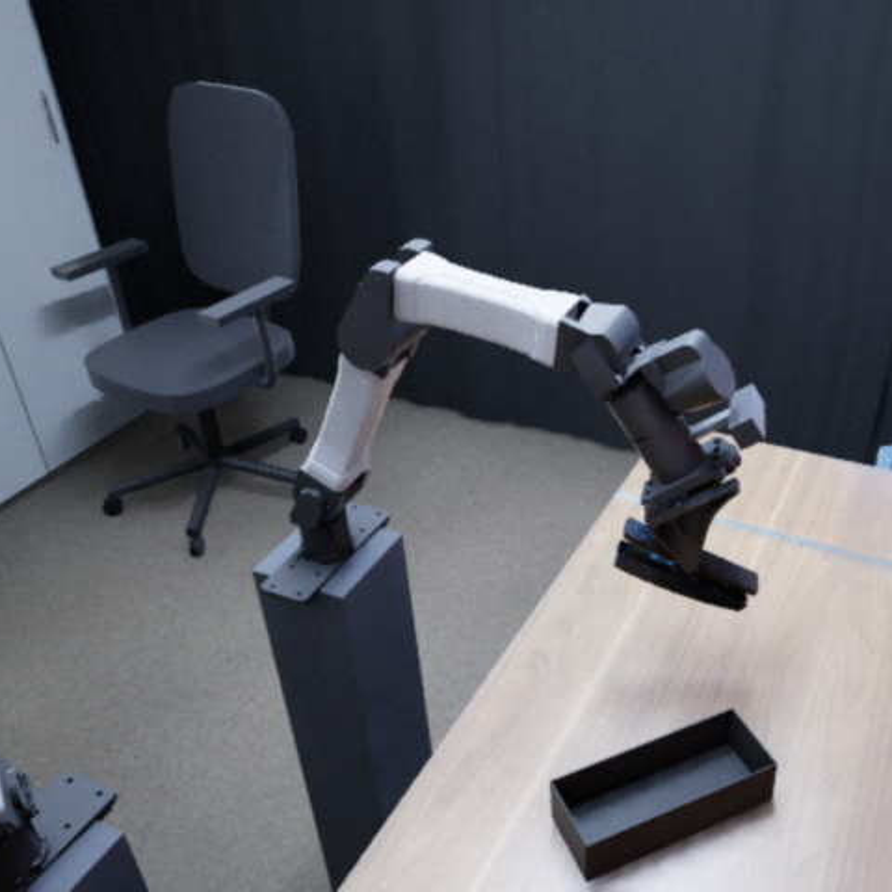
Q1. Report the point-to-point distance between the black stapler located at (647,556) and the black box located at (675,766).
A1. about 21.3cm

Q2. what length is the black box located at (675,766)
A2. about 21.2cm

Q3. Give me the range from the camera to the black stapler located at (647,556).
A3. about 102.4cm

